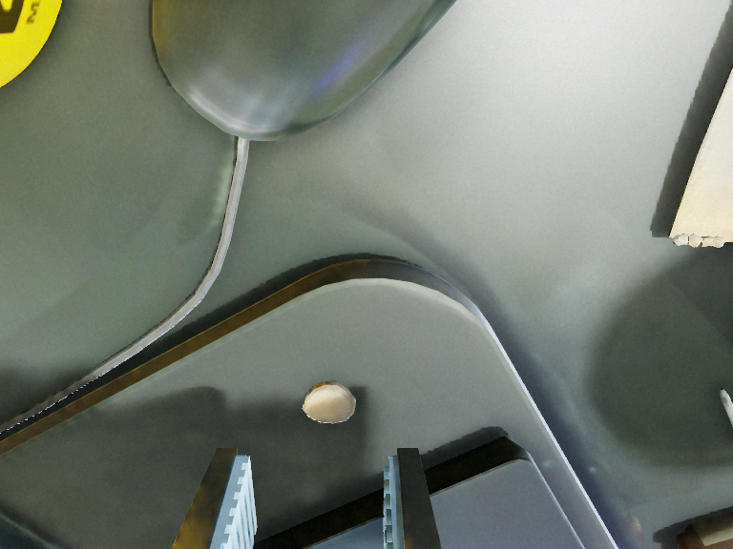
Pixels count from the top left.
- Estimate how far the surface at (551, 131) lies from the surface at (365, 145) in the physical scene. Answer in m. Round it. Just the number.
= 0.05
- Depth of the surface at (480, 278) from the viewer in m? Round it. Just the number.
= 0.17
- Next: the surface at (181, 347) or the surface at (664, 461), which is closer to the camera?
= surface at (181, 347)
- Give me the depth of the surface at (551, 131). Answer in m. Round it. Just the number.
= 0.15
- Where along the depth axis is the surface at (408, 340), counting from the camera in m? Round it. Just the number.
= 0.16
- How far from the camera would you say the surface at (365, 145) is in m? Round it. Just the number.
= 0.15
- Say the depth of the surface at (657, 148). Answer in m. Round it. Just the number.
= 0.15
